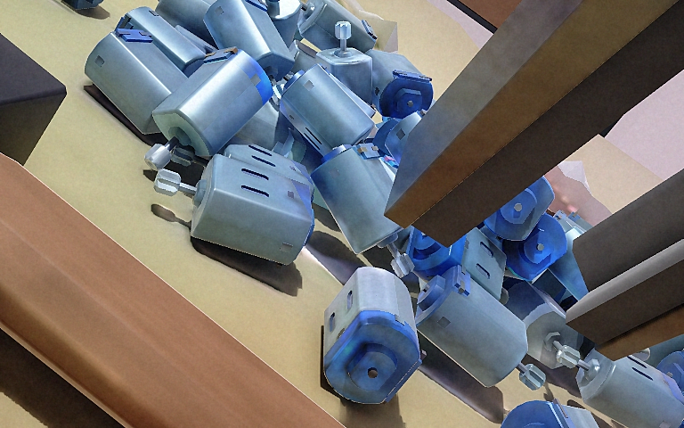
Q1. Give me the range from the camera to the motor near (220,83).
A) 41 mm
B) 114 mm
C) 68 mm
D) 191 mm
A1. D) 191 mm

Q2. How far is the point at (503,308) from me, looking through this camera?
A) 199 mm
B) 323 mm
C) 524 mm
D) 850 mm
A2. A) 199 mm

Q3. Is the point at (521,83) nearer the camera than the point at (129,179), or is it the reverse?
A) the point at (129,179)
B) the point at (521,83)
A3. B) the point at (521,83)

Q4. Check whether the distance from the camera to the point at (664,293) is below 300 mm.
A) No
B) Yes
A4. B) Yes

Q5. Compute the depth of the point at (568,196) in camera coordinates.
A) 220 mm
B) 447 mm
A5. B) 447 mm

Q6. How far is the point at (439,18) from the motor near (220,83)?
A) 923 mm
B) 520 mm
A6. A) 923 mm

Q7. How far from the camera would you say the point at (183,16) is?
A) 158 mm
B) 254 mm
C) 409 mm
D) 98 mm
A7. B) 254 mm

